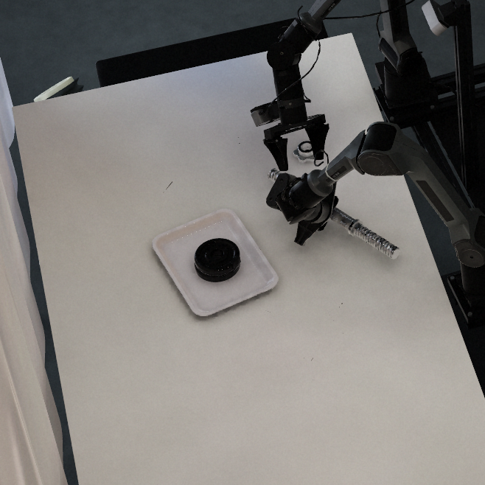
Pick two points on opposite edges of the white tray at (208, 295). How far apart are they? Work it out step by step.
Actual size ≈ 19.5 cm
Edges: (176, 285), (252, 238)
Size in pixels = √((252 − 176)² + (285 − 238)²) = 89 px
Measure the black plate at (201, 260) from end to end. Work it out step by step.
Actual size ≈ 9.5 cm
Edges: (194, 256), (240, 256)
Size in pixels = 240 − 194 = 46 px
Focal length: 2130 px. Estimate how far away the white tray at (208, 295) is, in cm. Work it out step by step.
Distance from the camera = focal length × actual size / size in pixels = 2130 × 19.5 / 89 = 466.7 cm
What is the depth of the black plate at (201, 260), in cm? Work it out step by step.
Distance from the camera = focal length × actual size / size in pixels = 2130 × 9.5 / 46 = 439.9 cm
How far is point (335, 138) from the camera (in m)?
4.663
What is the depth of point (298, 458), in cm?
405.6
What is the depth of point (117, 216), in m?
4.564
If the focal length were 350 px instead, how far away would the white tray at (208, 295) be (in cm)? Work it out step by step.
Distance from the camera = focal length × actual size / size in pixels = 350 × 19.5 / 89 = 76.7 cm
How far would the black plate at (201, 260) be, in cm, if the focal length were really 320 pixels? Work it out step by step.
Distance from the camera = focal length × actual size / size in pixels = 320 × 9.5 / 46 = 66.1 cm
